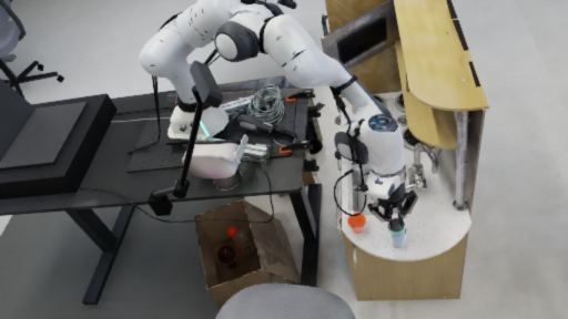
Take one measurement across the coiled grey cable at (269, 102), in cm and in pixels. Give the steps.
Physical size ~ 11.4 cm
Opposite edges: (254, 97), (282, 108)
Apparent size = sqrt((282 - 254)**2 + (108 - 97)**2) = 30 px
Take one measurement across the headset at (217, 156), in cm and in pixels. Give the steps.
Physical size ~ 11.5 cm
Opposite edges: (217, 140), (219, 178)
Apparent size = sqrt((219 - 217)**2 + (178 - 140)**2) = 38 px
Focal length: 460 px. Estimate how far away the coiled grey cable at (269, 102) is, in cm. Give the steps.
Depth = focal length * physical size / apparent size = 460 * 11.4 / 30 = 174.8 cm
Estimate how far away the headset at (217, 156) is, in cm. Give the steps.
Depth = focal length * physical size / apparent size = 460 * 11.5 / 38 = 139.2 cm
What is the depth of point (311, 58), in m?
1.100
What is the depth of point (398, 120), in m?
1.717
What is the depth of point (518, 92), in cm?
248.6
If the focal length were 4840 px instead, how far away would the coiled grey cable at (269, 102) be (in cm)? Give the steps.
Depth = focal length * physical size / apparent size = 4840 * 11.4 / 30 = 1839.2 cm
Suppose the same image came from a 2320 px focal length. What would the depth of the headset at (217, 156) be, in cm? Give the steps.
Depth = focal length * physical size / apparent size = 2320 * 11.5 / 38 = 702.1 cm
